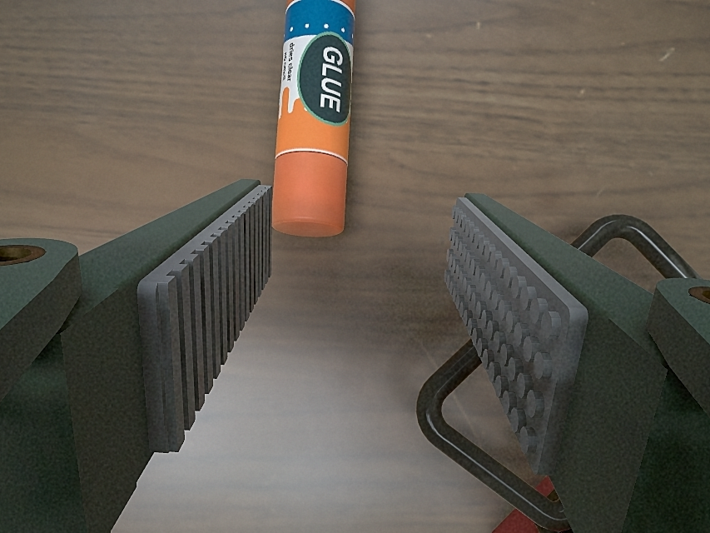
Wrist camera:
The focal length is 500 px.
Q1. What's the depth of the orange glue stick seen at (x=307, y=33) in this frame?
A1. Roughly 18.6 centimetres.

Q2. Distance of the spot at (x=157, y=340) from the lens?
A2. About 5.5 centimetres.

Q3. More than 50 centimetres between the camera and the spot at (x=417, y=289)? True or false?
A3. false

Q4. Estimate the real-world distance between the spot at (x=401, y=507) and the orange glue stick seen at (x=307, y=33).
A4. My estimate is 18.0 centimetres.

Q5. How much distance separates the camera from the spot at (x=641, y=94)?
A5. It's roughly 21.6 centimetres from the lens.

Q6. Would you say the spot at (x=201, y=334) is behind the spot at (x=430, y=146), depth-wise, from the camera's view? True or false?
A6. false

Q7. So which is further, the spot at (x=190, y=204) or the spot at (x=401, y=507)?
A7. The spot at (x=401, y=507) is more distant.

